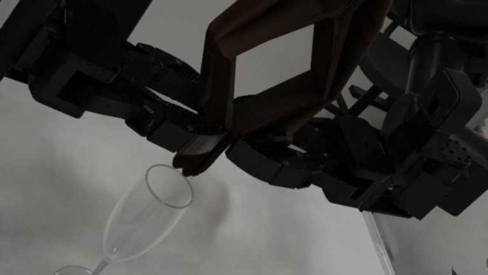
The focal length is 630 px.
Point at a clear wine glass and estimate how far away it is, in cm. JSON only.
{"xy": [121, 237], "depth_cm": 63.1}
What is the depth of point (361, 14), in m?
0.500
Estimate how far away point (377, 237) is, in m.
1.252
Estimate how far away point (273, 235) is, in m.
1.022
